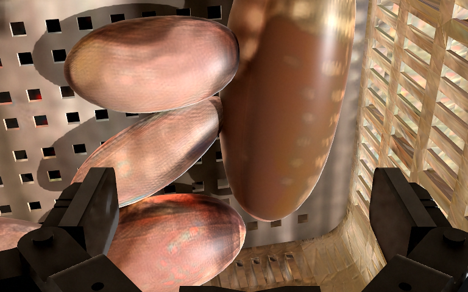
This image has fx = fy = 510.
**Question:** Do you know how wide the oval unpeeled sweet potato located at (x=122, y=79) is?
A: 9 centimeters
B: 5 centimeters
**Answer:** B

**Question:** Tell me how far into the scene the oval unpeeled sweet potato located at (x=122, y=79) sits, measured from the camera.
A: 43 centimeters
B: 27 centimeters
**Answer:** B

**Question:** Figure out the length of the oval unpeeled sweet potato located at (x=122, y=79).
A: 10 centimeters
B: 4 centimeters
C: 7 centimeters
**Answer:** A

